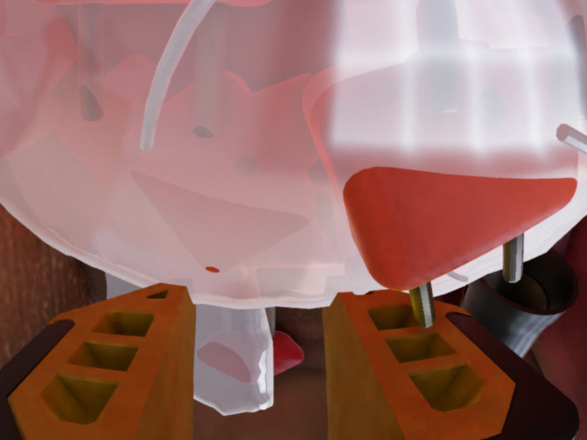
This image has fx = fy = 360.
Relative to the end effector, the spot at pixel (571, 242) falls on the right.
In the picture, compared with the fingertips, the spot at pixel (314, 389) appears lower.
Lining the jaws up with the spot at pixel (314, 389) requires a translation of 26 mm right and 73 mm down.
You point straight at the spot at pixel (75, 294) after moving 67 mm left and 26 mm down.
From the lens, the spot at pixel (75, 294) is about 119 mm away.
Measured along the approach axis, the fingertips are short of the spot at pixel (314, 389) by 7 mm.
